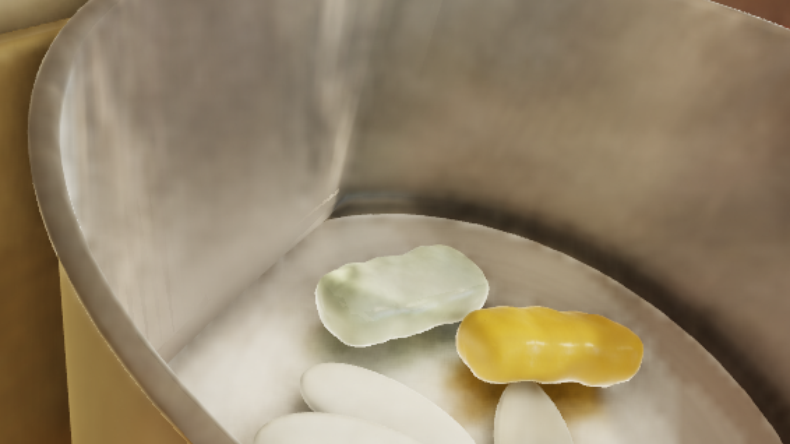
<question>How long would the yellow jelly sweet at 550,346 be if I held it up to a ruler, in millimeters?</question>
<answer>It comes to about 22mm.</answer>
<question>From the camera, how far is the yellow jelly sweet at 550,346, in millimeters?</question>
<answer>About 72mm from the camera.</answer>
